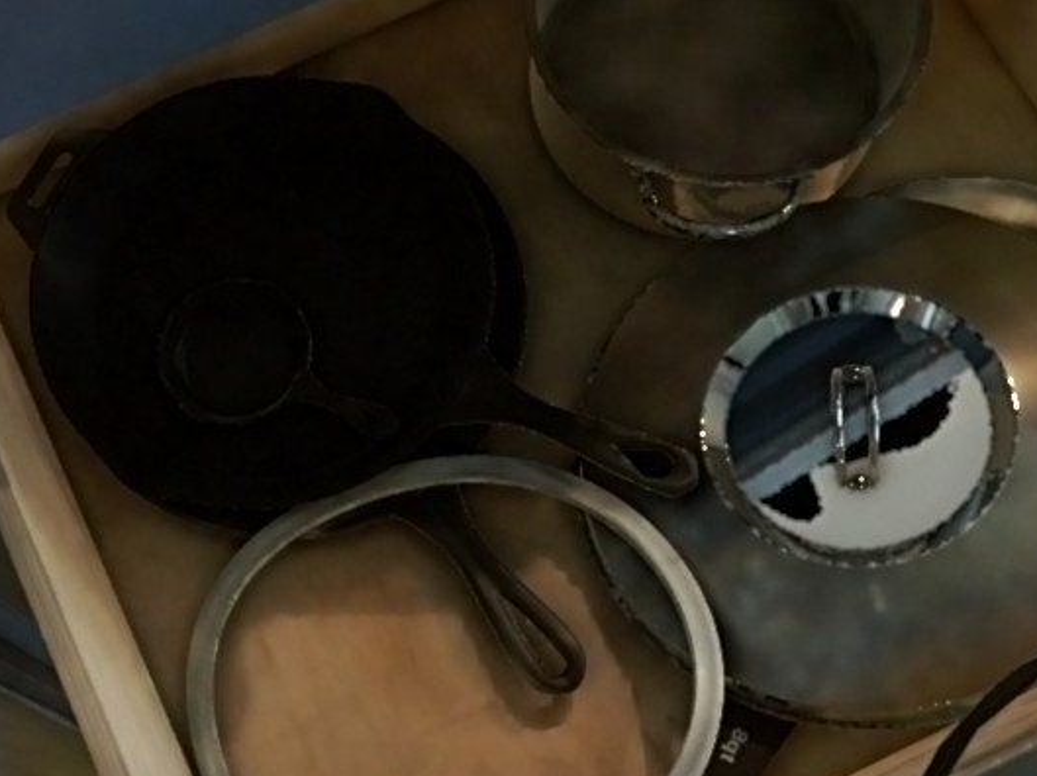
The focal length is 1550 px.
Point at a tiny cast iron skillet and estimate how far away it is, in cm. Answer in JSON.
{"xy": [265, 349], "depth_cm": 86.9}
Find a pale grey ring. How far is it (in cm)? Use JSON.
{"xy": [471, 465], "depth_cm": 82.1}
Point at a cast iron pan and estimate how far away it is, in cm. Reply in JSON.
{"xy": [430, 508], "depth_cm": 82.8}
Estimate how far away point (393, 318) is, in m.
0.874
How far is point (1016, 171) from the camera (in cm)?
88.8
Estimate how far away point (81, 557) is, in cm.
78.0
